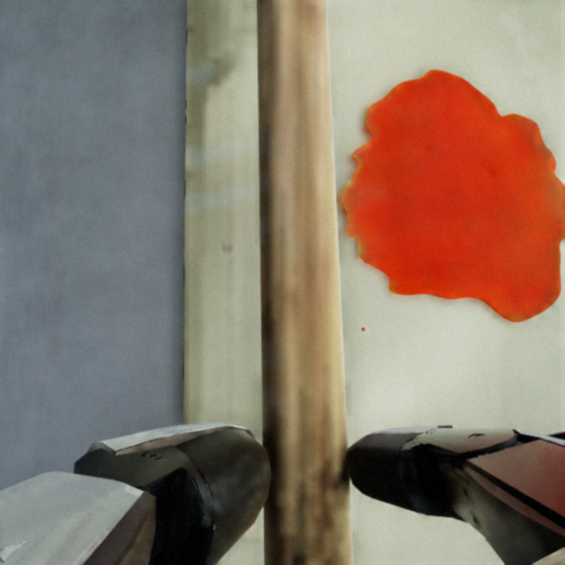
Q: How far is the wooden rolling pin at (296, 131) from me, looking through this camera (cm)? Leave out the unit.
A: 11.7
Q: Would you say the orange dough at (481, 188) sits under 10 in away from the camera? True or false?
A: true
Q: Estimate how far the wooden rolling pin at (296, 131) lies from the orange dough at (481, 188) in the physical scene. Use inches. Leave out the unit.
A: 3.7
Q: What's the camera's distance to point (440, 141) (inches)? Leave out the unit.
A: 6.5
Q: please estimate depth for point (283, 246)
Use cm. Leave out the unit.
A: 11.2
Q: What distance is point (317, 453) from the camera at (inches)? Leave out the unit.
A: 4.0
